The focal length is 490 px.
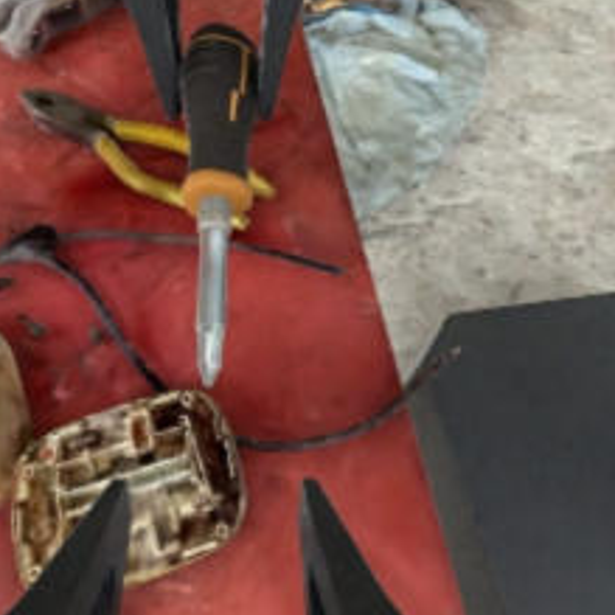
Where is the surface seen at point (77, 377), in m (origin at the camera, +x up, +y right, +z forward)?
(-0.028, -0.108, 0.213)

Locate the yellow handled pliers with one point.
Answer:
(102, 127)

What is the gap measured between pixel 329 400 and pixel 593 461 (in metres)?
0.518

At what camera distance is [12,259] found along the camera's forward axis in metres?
0.227

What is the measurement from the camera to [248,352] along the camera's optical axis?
229 mm

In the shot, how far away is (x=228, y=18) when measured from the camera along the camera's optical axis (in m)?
0.338

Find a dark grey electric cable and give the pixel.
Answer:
(29, 248)

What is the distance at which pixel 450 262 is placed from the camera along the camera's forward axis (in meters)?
1.037

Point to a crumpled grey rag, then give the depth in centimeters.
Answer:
(43,1), 27.8 centimeters

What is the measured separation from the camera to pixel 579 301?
0.723m

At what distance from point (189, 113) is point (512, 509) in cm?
58.7

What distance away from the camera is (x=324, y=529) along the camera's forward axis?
0.313 feet

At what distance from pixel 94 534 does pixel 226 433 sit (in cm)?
11.6

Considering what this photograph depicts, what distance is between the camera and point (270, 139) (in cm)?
28.7

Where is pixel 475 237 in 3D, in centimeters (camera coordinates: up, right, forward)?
(17.2, 32.7, 107.1)

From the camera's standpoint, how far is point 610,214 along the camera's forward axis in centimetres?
113.5

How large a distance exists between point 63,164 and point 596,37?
5.443 ft
